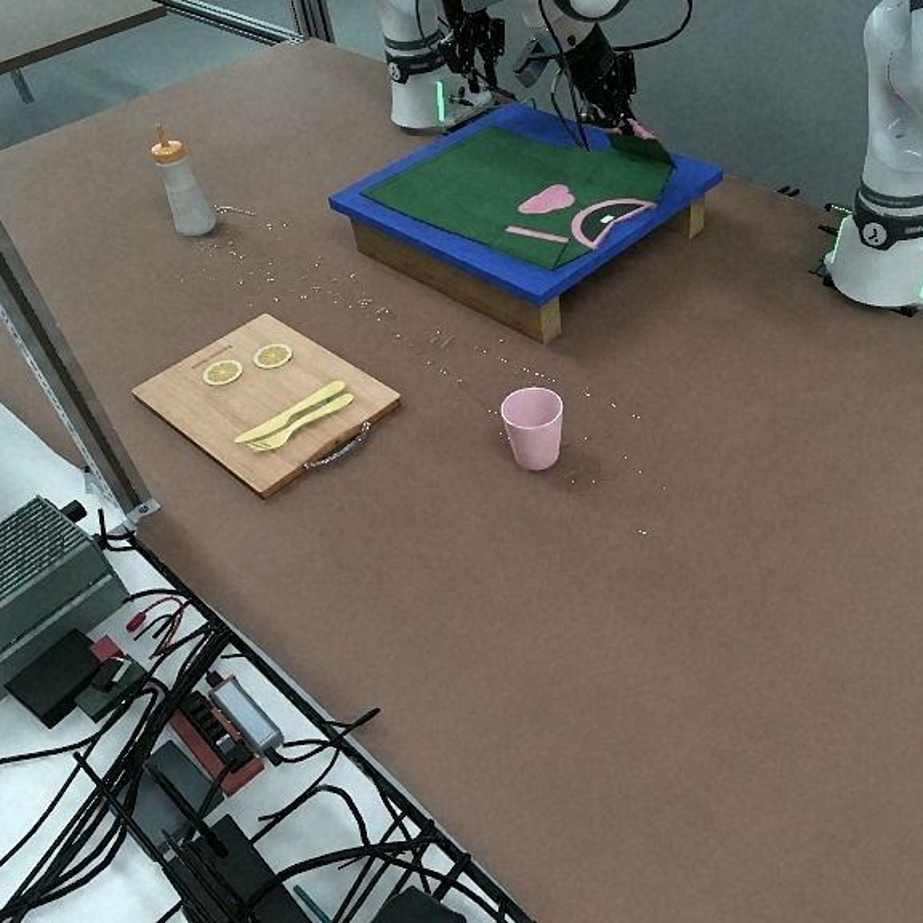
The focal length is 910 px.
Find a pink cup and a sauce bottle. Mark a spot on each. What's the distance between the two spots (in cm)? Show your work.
Pink cup: at (542, 412), depth ≈ 117.5 cm
Sauce bottle: at (191, 197), depth ≈ 161.4 cm
Offset across the image ≈ 75.0 cm
Depth offset = 161.4 − 117.5 = 43.9 cm
Distance = √(offset across the image² + depth offset²) = √(75.0² + 43.9²) = 86.9 cm
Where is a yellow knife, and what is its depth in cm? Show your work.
Pixel: (316, 396)
Opposite edges: (242, 442), (345, 383)
Apparent size = √((345 − 242)² + (442 − 383)²) = 119 px
Physical size ≈ 16.4 cm
Distance = focal length × physical size ÷ apparent size = 910 × 16.4 ÷ 119 = 125.4 cm
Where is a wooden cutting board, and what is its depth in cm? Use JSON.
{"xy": [250, 403], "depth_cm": 128.1}
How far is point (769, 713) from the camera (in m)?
0.904
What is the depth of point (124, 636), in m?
1.036
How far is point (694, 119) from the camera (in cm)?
242.8
